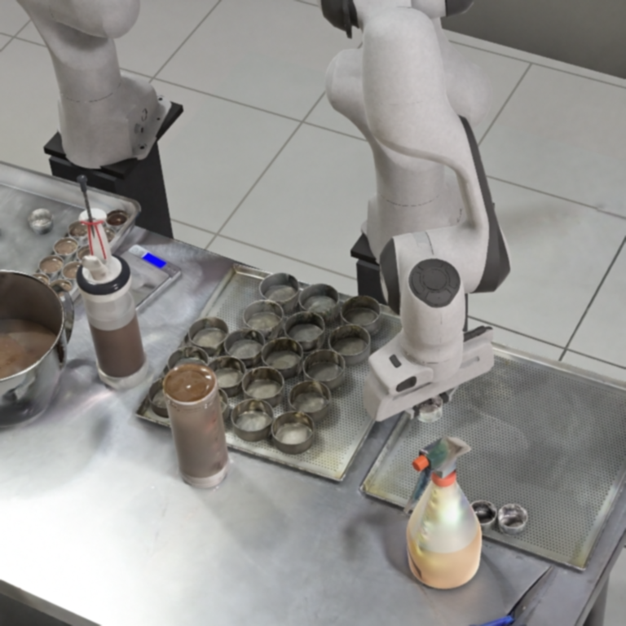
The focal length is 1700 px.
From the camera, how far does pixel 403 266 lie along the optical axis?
91.15 inches

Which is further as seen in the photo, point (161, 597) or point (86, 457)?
point (86, 457)

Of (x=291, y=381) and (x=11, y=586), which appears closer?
(x=11, y=586)

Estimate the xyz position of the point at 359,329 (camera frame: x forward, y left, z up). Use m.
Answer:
(2.692, -0.074, -0.026)

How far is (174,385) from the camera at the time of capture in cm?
241.5

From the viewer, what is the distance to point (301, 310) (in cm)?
273.0

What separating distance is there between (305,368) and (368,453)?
18.7 centimetres

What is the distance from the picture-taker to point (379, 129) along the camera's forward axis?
225.2cm

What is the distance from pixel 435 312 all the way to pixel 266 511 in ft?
1.435

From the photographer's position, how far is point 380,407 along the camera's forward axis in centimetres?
239.2

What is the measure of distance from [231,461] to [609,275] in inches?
67.16

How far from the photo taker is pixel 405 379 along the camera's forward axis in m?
2.351

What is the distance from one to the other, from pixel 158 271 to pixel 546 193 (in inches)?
64.93

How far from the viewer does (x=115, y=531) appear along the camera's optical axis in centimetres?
248.5

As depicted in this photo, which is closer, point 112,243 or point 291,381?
point 291,381

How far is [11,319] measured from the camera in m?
2.690

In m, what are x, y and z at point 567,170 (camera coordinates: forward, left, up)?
(4.276, -0.639, 0.357)

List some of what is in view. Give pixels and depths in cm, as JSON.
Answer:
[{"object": "small empty cup", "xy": [37, 222], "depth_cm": 293.5}, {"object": "spray bottle", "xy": [448, 535], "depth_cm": 230.3}]
